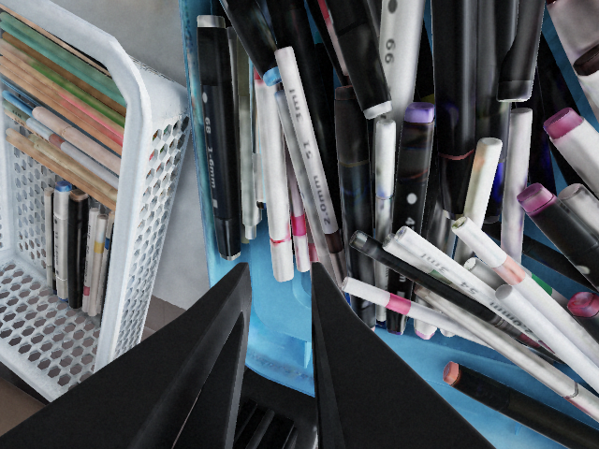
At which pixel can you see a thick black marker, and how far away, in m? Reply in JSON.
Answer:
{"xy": [223, 156], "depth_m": 0.211}

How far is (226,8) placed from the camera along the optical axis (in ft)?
0.539

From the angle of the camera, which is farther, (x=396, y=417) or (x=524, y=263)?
(x=524, y=263)

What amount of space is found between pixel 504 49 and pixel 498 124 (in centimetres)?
2.9

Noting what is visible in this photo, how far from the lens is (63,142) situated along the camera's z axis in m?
0.285

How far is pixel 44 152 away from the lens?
30.1 centimetres

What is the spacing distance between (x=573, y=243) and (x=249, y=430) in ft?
1.756

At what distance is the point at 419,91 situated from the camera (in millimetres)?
167

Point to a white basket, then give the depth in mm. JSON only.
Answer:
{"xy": [167, 98], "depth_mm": 199}

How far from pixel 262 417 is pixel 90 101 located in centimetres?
51.3

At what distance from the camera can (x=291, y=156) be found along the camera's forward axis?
190mm

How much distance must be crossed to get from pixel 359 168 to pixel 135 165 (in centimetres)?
11.5

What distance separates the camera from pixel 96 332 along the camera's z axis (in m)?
1.219

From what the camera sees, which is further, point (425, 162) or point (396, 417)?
point (425, 162)

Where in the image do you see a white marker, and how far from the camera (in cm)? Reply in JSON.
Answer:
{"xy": [413, 238], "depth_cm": 15.7}

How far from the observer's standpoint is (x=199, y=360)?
0.198 feet

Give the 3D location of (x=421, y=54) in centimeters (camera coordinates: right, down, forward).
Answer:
(5.9, -8.2, 16.2)

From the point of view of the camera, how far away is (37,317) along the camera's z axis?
370mm

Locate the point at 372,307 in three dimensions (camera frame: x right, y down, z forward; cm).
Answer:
(4.6, 5.1, 20.9)

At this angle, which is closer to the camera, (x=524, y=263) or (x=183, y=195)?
(x=524, y=263)
